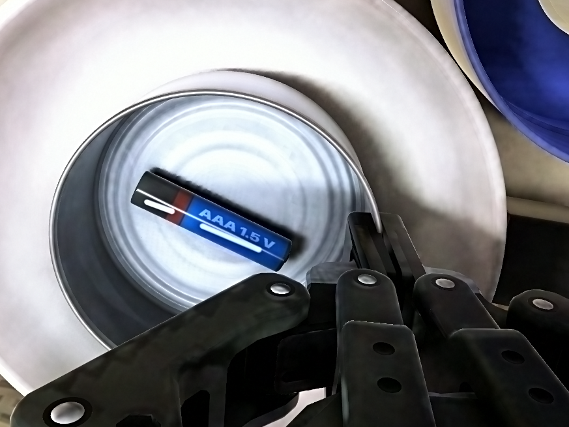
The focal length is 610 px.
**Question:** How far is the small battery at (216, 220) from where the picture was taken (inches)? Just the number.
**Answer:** 6.9

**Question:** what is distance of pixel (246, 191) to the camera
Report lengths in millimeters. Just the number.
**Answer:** 184

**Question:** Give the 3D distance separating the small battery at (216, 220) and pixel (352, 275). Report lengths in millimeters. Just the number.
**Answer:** 62

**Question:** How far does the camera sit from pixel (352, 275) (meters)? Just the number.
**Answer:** 0.125

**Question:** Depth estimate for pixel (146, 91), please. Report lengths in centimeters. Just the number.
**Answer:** 17.7

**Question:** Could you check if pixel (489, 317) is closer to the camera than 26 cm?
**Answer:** yes

